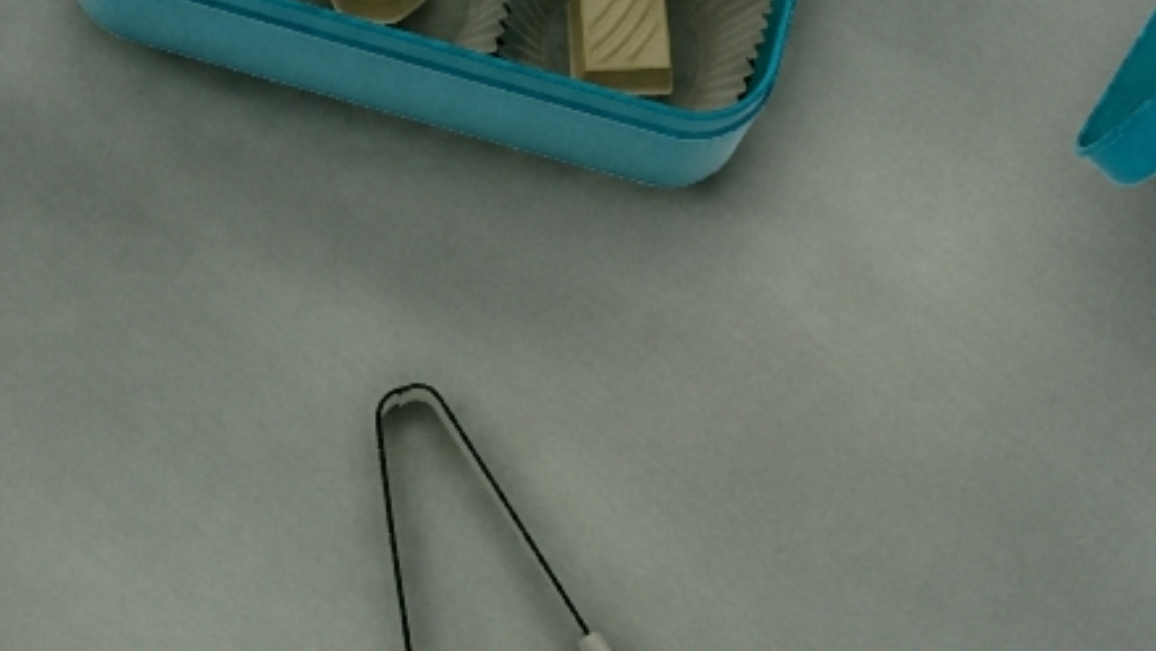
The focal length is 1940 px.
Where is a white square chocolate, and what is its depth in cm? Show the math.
Location: (626, 35)
Endpoints: (567, 42), (669, 42)
Apparent size = 669 - 567 = 102 px
True size ≈ 2.8 cm
Distance = focal length · true size / apparent size = 1940 · 2.8 / 102 = 53.3 cm
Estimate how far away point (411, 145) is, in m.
0.508
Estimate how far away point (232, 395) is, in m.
0.486
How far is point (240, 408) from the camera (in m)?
0.486
